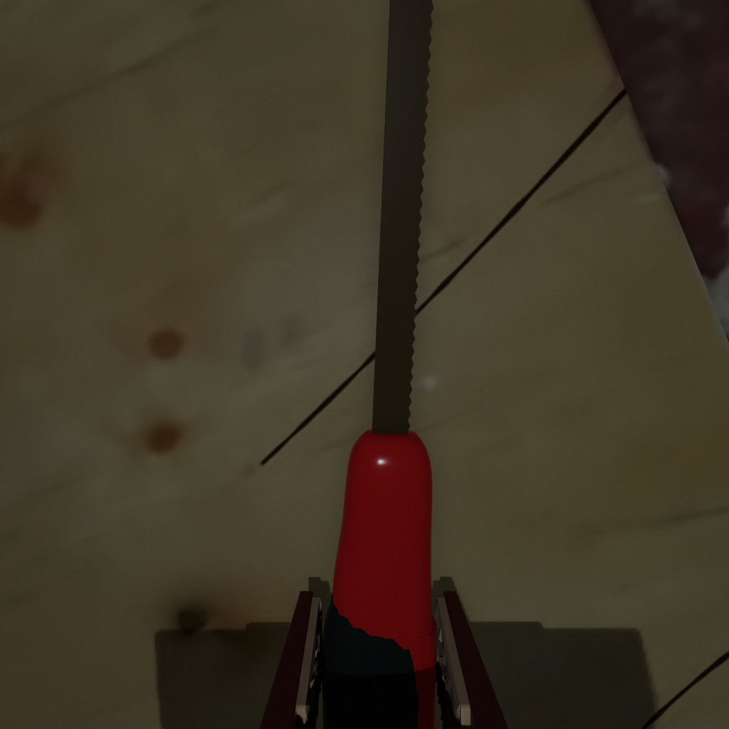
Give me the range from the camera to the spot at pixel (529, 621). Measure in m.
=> 0.170
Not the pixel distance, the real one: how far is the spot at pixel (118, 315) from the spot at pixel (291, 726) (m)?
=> 0.108
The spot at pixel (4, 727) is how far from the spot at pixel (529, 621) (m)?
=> 0.167
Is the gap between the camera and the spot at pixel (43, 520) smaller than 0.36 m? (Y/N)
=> Y
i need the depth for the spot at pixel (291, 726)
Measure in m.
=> 0.107
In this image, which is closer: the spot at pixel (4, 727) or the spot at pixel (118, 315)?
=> spot at pixel (118, 315)
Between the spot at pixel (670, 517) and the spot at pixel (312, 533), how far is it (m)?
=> 0.105
